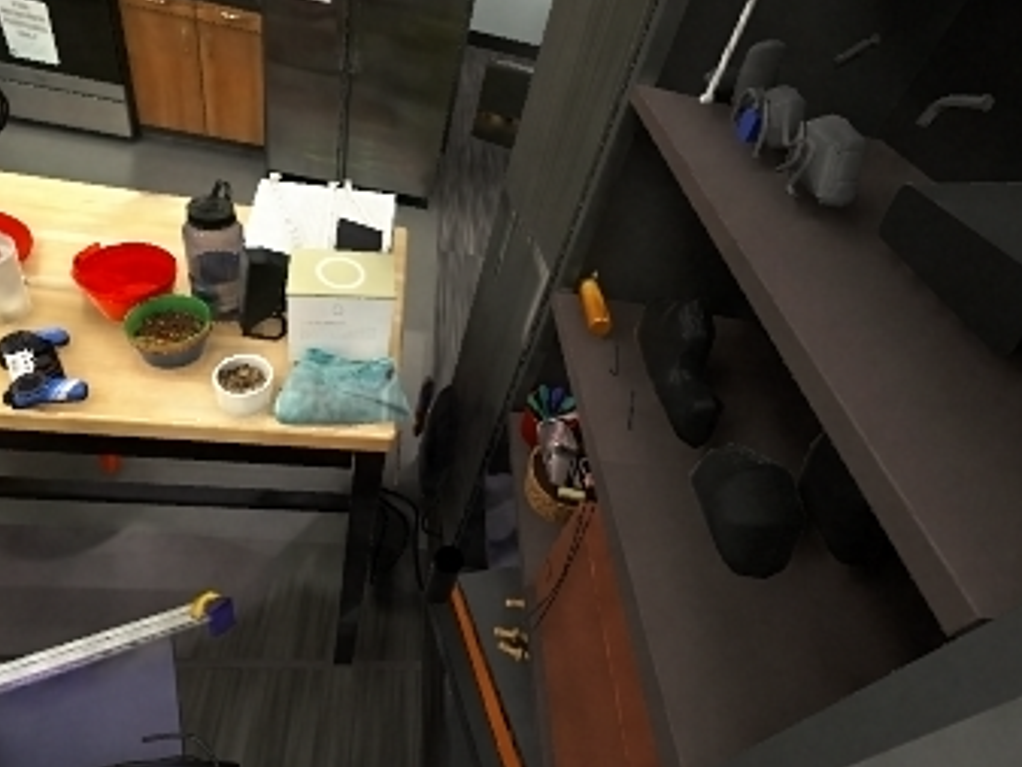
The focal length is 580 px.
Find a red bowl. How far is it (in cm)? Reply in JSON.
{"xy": [119, 286], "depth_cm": 100.8}
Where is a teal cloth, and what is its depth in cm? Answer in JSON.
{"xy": [353, 395], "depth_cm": 91.6}
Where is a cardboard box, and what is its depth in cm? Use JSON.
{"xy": [356, 304], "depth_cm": 91.5}
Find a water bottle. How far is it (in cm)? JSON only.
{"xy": [207, 271], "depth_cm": 92.6}
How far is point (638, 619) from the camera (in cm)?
61.2
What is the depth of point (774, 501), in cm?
66.9
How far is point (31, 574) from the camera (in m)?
1.552
